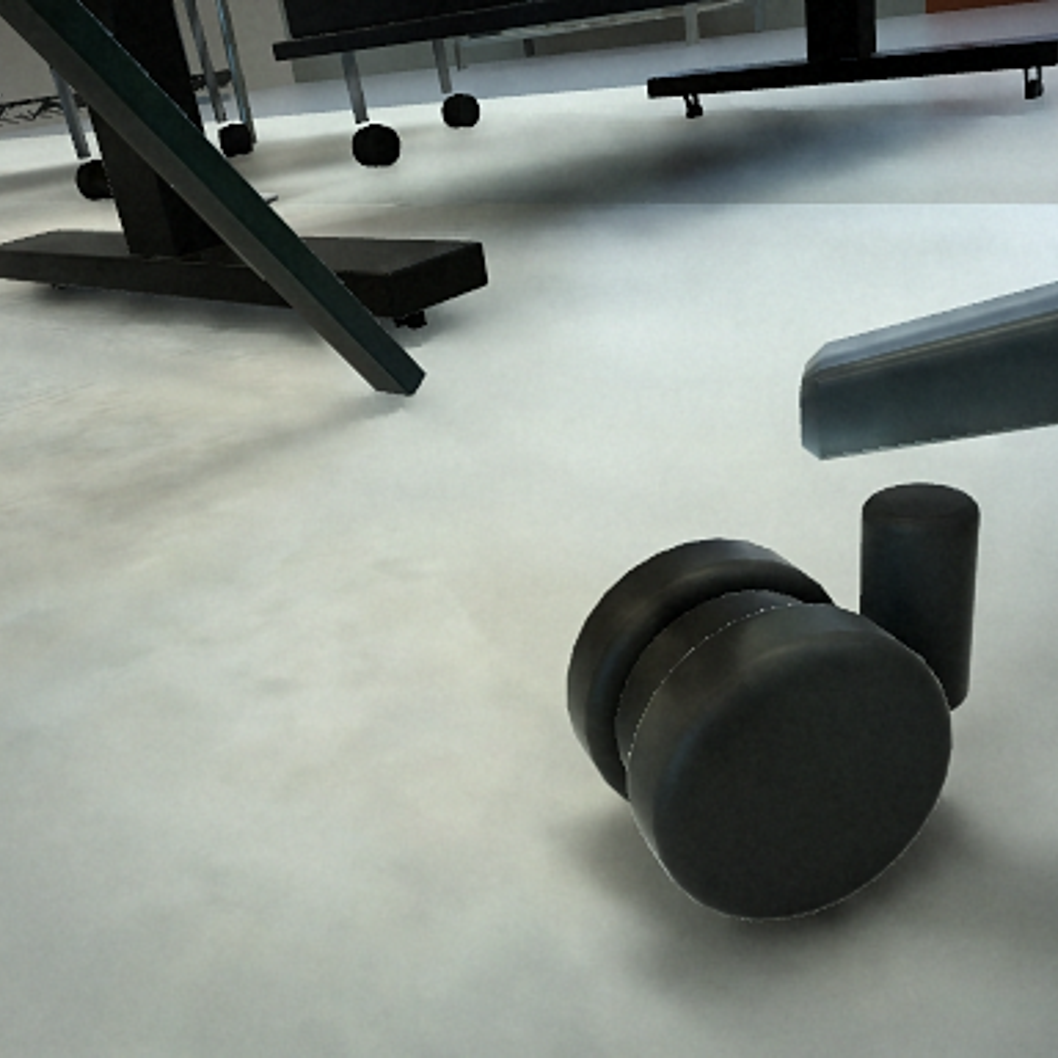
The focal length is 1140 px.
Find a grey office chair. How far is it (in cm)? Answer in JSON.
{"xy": [822, 759], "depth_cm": 20.5}
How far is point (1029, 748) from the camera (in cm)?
26.3
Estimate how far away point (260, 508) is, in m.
0.468
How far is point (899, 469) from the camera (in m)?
0.417
